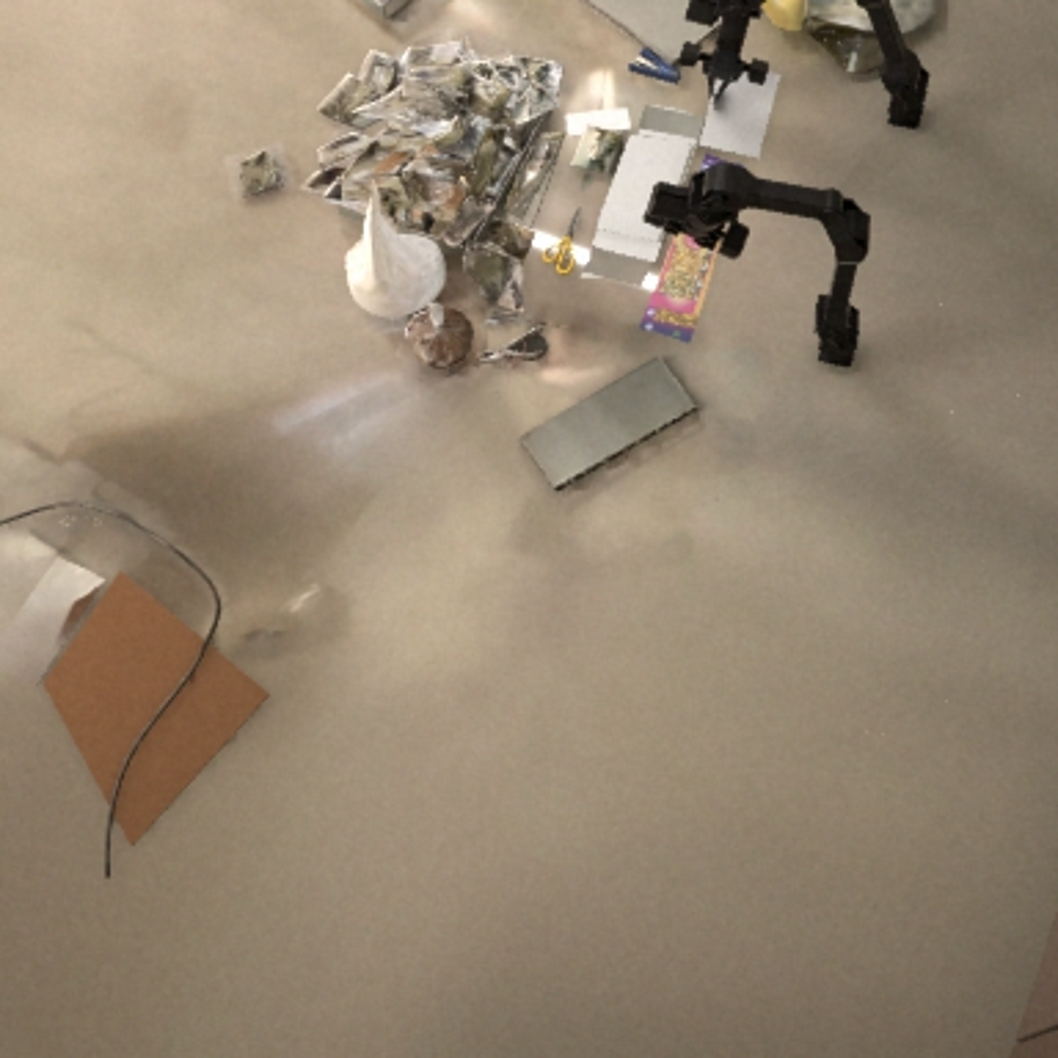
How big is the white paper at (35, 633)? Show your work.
Physical span ~ 24.0 cm
Opposite edges: (10, 674), (79, 567)
Apparent span = sqrt((79 - 10)**2 + (674 - 567)**2) = 127 px
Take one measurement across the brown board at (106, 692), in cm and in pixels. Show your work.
Physical span ~ 29.9 cm
Opposite edges: (76, 743), (160, 603)
Apparent span = sqrt((160 - 76)**2 + (743 - 603)**2) = 163 px
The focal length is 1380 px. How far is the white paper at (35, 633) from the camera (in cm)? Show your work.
Distance from the camera = focal length * physical span / apparent span = 1380 * 24.0 / 127 = 260.8 cm
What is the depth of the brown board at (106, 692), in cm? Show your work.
Distance from the camera = focal length * physical span / apparent span = 1380 * 29.9 / 163 = 253.1 cm
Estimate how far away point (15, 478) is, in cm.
277.3
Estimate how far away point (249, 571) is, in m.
2.628
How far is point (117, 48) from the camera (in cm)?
325.2
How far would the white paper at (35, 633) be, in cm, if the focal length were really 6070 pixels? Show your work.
Distance from the camera = focal length * physical span / apparent span = 6070 * 24.0 / 127 = 1147.1 cm
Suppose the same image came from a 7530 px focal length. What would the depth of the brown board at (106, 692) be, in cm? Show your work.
Distance from the camera = focal length * physical span / apparent span = 7530 * 29.9 / 163 = 1381.3 cm
